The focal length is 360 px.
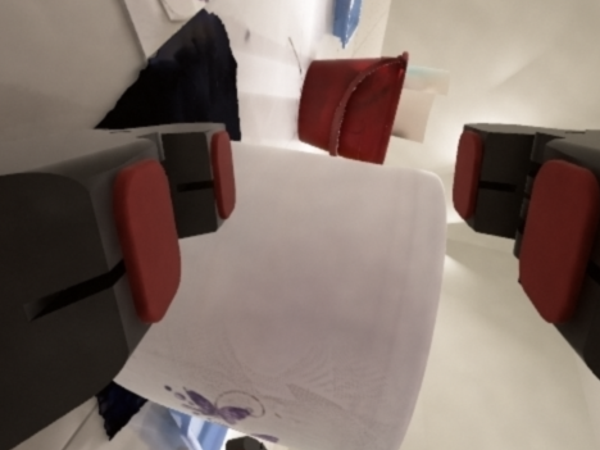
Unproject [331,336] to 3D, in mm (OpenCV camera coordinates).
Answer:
(18, 61, 193)

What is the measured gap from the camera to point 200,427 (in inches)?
21.36

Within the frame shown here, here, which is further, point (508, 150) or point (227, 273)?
point (227, 273)

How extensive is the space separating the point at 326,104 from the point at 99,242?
65.0 centimetres

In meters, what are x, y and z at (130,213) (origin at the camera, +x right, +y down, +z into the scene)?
(-0.031, -0.002, 0.071)

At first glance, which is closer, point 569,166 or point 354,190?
point 569,166

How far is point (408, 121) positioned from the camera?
2.676 ft

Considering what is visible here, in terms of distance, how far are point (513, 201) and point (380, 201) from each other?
0.339 ft

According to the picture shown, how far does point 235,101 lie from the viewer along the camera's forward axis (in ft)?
1.28

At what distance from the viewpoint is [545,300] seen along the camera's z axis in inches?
2.92

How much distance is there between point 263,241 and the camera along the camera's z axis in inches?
8.28

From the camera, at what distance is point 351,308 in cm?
19.3

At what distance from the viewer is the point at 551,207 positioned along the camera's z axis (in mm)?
74

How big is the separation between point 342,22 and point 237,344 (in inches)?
32.08

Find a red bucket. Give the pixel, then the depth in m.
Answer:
[332,109], 0.666 m

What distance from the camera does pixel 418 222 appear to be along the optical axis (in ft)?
0.68

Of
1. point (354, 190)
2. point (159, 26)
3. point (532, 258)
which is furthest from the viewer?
point (159, 26)

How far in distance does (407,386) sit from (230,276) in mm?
114
